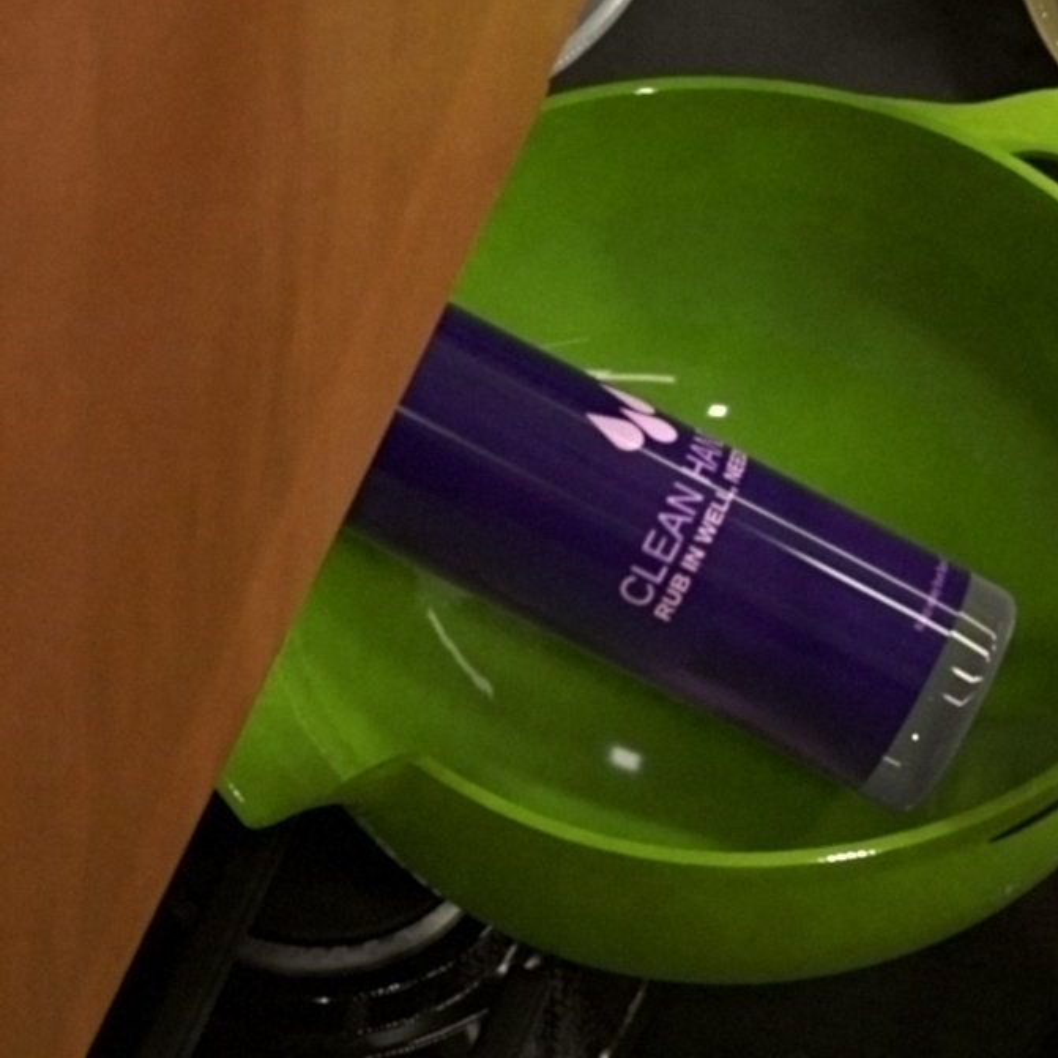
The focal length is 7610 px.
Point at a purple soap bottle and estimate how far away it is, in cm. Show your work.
Position in the image: (770, 655)
Opposite edges: (626, 673), (741, 451)
Apparent size = sqrt((741 - 626)^2 + (673 - 451)^2) = 250 px
True size: about 4.7 cm
Distance from the camera = focal length * true size / apparent size = 7610 * 4.7 / 250 = 143.1 cm
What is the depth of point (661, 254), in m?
1.502
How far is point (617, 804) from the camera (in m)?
1.460
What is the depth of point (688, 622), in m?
1.427
